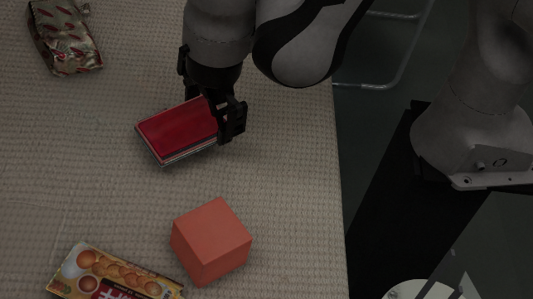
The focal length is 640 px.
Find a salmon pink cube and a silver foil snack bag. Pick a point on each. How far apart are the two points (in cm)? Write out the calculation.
Salmon pink cube: at (205, 233), depth ≈ 79.3 cm
Silver foil snack bag: at (63, 51), depth ≈ 98.3 cm
Gap across the image ≈ 34.7 cm
Depth gap = 98.3 − 79.3 = 19.0 cm
Distance = √(gap across the image² + depth gap²) = √(34.7² + 19.0²) = 39.6 cm
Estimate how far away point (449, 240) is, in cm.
117.8
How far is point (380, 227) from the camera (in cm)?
117.0
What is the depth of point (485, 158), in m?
1.00
